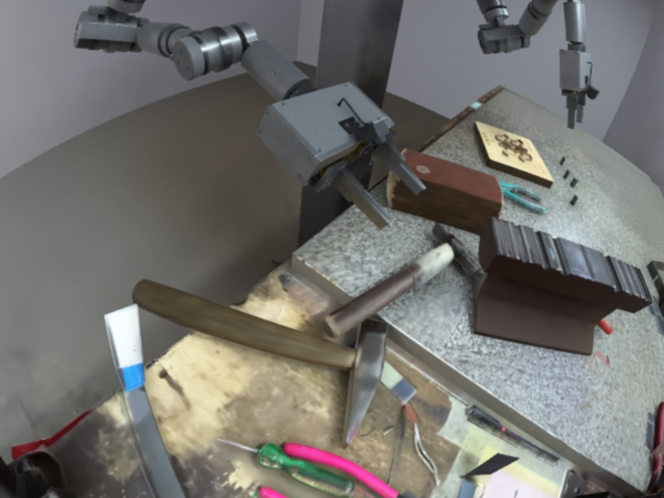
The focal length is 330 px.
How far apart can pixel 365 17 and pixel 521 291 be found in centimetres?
60.5

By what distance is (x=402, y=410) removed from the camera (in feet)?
1.009

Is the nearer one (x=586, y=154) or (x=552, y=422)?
(x=552, y=422)

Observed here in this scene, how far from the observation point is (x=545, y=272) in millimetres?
286

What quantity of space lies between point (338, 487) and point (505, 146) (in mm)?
730

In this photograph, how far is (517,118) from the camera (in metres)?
0.911

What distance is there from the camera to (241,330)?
321mm

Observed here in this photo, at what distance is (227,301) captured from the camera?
55.97 inches

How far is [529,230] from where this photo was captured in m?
0.314

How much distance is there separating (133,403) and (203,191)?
182.8cm

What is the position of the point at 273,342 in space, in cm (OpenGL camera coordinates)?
(-5.8, -9.4, -32.0)

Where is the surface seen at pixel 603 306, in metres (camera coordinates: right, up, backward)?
(0.355, -0.076, -0.325)

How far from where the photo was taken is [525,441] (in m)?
0.281

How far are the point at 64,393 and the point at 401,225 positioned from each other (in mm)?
1463

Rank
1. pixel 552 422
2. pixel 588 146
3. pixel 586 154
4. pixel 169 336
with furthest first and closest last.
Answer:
pixel 169 336, pixel 588 146, pixel 586 154, pixel 552 422

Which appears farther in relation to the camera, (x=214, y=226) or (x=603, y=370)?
(x=214, y=226)

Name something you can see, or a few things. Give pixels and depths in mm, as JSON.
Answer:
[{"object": "brown wooden handled hammer", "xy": [216, 314], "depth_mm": 326}, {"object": "green screwdriver", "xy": [328, 487], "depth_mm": 234}, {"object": "dark corrugated block", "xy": [567, 300], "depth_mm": 334}, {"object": "light wooden template board", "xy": [500, 156], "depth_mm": 631}]

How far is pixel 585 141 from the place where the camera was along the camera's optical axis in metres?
0.941
